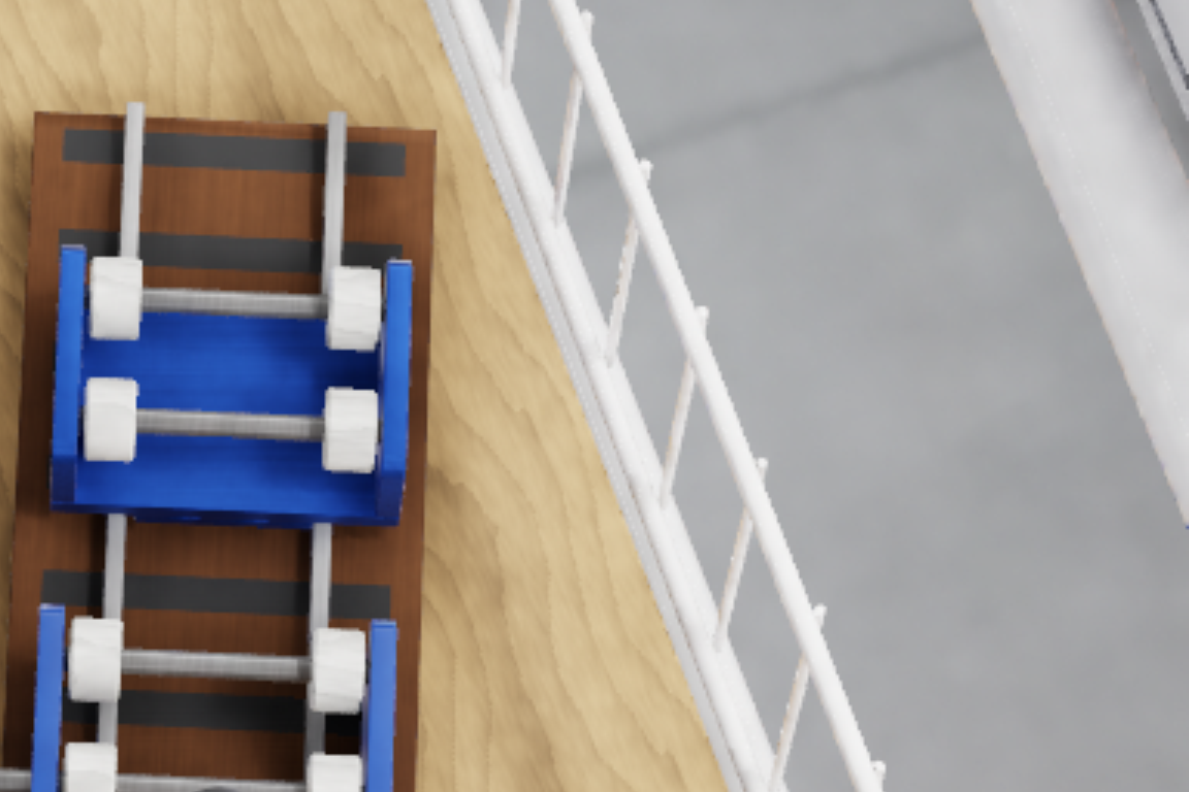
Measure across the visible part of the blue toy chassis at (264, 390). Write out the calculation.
True span ≈ 5.6 cm
Opposite edges: (56, 381), (408, 397)
Apparent span = sqrt((408 - 56)^2 + (397 - 381)^2) = 352 px
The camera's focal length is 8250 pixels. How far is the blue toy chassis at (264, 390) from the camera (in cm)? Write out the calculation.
Depth = focal length * true span / apparent span = 8250 * 5.6 / 352 = 131.2 cm
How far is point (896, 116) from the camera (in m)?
2.393
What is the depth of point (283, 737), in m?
1.313
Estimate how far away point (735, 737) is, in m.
1.324
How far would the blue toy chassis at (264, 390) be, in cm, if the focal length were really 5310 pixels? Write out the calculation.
Depth = focal length * true span / apparent span = 5310 * 5.6 / 352 = 84.5 cm
